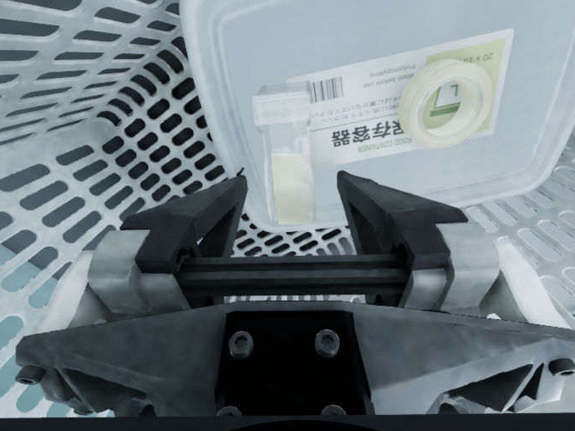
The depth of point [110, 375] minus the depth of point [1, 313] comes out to -8 cm.
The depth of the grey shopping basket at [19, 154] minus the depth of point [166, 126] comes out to -7 cm.
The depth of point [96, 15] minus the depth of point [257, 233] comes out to -10 cm.
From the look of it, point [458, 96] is 15 cm from the camera.
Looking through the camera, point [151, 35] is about 17 cm away.
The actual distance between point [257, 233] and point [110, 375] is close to 24 cm.
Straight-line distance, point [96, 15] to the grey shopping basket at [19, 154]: 11 cm.
